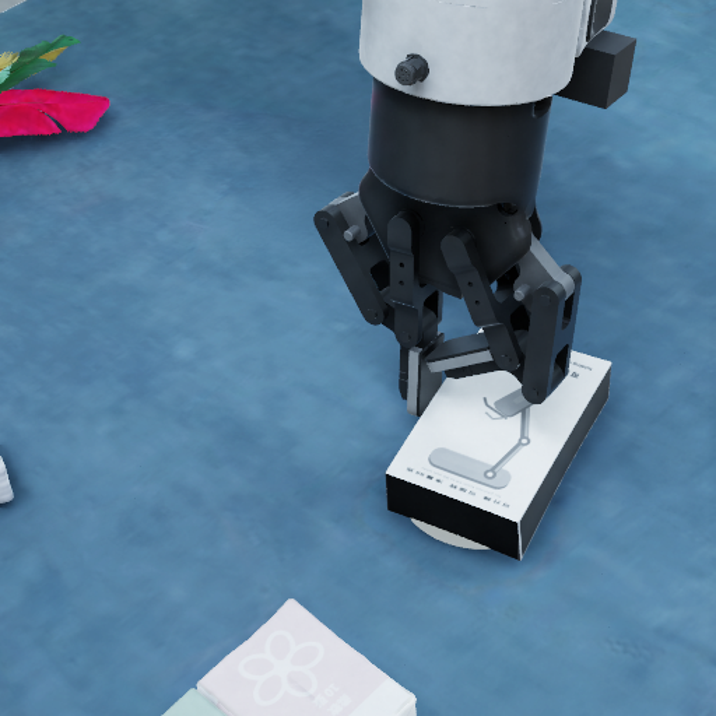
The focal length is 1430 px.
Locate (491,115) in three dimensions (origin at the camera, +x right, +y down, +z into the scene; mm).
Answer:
(53, -96, 564)

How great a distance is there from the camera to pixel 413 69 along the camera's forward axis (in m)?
0.544

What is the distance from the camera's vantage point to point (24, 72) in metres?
0.868

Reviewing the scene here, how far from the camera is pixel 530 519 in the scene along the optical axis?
0.645 meters

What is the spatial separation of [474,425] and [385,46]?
0.195m

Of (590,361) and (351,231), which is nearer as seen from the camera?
(351,231)

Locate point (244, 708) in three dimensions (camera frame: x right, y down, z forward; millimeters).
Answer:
(-44, 134, 549)

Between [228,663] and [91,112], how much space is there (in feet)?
1.468

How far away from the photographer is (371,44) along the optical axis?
0.567m

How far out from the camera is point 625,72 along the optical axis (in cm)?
63.2

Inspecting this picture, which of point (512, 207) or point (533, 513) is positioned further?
point (533, 513)

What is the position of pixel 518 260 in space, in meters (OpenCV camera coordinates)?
(0.068, -0.042, 0.612)

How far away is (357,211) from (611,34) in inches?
5.39

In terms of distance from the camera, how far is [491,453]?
2.161 ft

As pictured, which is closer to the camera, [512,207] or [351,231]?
[512,207]

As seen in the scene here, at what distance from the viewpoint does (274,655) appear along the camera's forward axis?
56.6 centimetres

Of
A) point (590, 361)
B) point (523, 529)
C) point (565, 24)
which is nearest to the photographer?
point (565, 24)

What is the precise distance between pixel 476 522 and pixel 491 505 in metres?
0.013

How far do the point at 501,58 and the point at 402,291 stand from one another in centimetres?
13.3

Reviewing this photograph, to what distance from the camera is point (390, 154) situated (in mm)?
587

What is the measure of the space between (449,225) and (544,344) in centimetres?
6.6

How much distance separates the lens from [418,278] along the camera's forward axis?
0.641 m

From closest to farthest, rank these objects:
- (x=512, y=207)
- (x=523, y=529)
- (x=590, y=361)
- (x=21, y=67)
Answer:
(x=512, y=207), (x=523, y=529), (x=590, y=361), (x=21, y=67)
